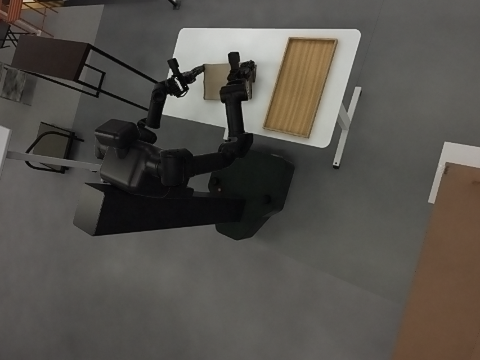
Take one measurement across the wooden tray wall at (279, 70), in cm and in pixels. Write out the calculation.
True span ~ 48.6 cm
Edge pixels: (264, 127), (289, 38)
Span in pixels = sqrt((289 - 264)**2 + (127 - 38)**2) = 92 px
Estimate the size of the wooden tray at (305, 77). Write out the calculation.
True span ~ 48.2 cm
Edge pixels: (286, 131), (312, 41)
Span in pixels = sqrt((312 - 286)**2 + (131 - 41)**2) = 94 px
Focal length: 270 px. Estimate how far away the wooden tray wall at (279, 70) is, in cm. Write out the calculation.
Depth = focal length * true span / span in pixels = 270 * 48.6 / 92 = 142.6 cm
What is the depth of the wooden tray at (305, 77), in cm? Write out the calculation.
Depth = focal length * true span / span in pixels = 270 * 48.2 / 94 = 138.4 cm
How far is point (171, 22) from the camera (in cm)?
302.4
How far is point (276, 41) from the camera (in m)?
1.492
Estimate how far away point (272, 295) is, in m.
2.188
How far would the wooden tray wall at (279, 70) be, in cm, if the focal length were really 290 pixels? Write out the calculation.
Depth = focal length * true span / span in pixels = 290 * 48.6 / 92 = 153.2 cm
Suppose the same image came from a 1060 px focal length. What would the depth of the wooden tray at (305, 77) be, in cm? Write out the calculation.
Depth = focal length * true span / span in pixels = 1060 * 48.2 / 94 = 543.5 cm
